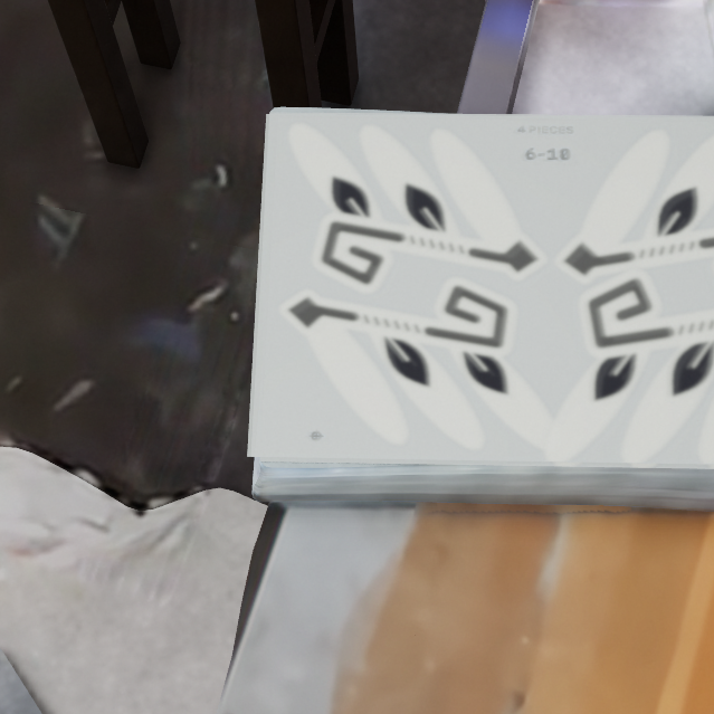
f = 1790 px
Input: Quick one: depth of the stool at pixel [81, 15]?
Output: 157 centimetres.
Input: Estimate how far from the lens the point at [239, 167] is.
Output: 184 centimetres.
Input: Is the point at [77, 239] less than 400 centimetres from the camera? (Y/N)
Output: Y.
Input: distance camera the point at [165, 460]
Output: 173 centimetres.
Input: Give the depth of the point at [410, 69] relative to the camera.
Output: 187 centimetres.
